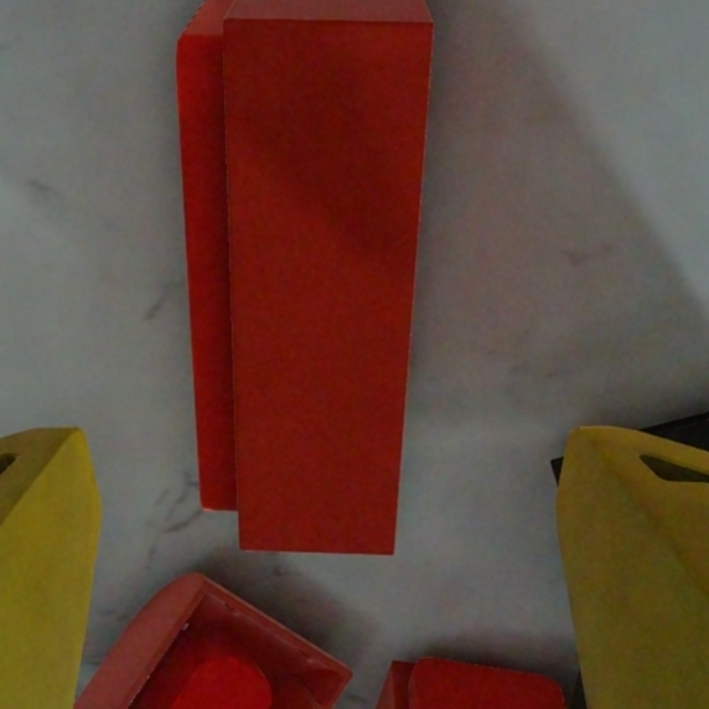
- sideways alignment to the spot at (254, 585): left 12 millimetres
- the spot at (153, 686) offset from gripper (L/R): left 29 millimetres
- L/R of the spot at (546, 200) w.r.t. gripper: right
- the spot at (546, 200) depth value: 124 millimetres
